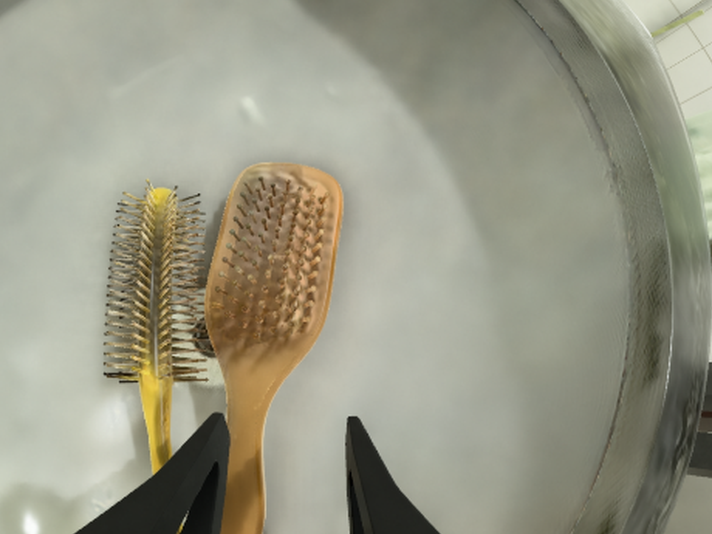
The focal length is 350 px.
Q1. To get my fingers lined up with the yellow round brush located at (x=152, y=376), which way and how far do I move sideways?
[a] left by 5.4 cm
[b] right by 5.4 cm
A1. a

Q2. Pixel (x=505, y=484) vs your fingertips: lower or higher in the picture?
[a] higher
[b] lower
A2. b

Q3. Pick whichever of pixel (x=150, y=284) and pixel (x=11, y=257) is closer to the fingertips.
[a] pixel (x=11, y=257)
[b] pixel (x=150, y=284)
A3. b

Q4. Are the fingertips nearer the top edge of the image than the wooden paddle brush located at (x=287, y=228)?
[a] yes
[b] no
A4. b

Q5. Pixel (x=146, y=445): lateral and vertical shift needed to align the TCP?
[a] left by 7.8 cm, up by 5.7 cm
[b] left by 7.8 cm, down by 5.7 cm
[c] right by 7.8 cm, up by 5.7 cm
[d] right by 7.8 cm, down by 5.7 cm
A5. b

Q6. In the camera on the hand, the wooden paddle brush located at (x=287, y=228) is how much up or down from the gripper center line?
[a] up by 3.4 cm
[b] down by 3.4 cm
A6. a

